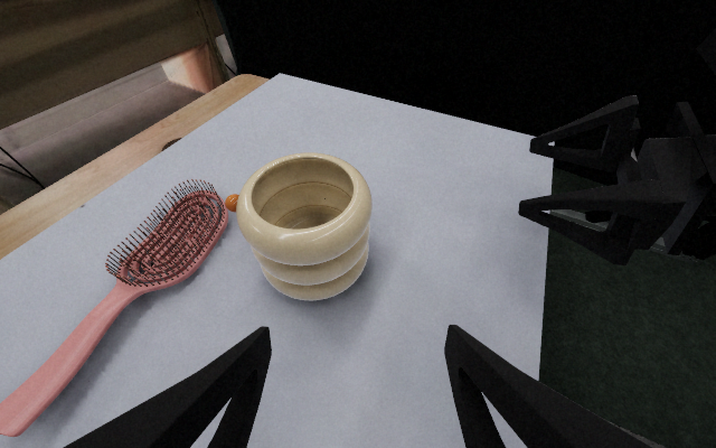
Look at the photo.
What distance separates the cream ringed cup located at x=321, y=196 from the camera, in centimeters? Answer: Looking through the camera, the cream ringed cup located at x=321, y=196 is about 28 centimetres away.
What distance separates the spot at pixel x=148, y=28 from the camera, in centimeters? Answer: Looking through the camera, the spot at pixel x=148, y=28 is about 125 centimetres away.
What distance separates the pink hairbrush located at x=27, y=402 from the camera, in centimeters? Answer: Looking through the camera, the pink hairbrush located at x=27, y=402 is about 18 centimetres away.
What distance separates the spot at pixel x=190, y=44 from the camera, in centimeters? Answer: Looking through the camera, the spot at pixel x=190, y=44 is about 143 centimetres away.
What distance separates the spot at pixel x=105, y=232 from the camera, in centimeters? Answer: Looking through the camera, the spot at pixel x=105, y=232 is about 30 centimetres away.
